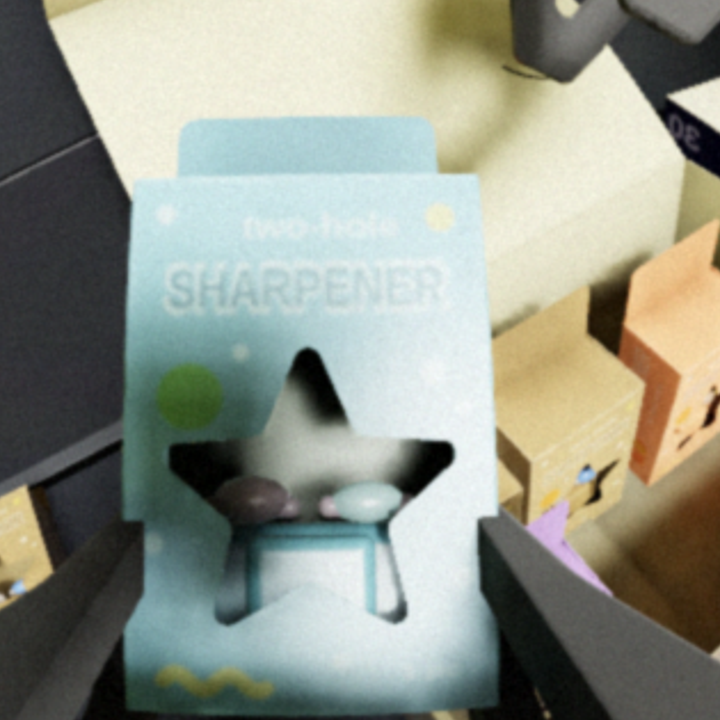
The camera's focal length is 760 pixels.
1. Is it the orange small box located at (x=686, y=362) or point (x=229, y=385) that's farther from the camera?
orange small box located at (x=686, y=362)
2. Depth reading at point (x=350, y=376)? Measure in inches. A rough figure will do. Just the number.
4
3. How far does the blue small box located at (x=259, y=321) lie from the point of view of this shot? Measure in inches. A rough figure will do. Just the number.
4
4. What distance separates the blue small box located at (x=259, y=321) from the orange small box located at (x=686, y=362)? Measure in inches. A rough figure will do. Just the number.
8
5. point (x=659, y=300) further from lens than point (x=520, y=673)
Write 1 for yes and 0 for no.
1
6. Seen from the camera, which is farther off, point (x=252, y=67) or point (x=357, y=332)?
point (x=252, y=67)
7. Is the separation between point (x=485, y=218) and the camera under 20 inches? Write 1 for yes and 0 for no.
1
